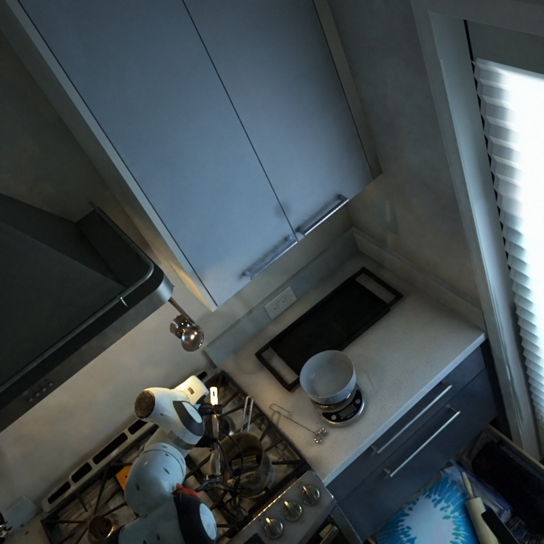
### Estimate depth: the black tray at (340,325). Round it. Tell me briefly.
Around 8 feet.

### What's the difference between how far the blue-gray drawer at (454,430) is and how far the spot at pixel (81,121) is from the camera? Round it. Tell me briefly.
3 feet farther.

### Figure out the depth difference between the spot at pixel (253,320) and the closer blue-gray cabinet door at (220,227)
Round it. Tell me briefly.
It's 2 feet farther away.

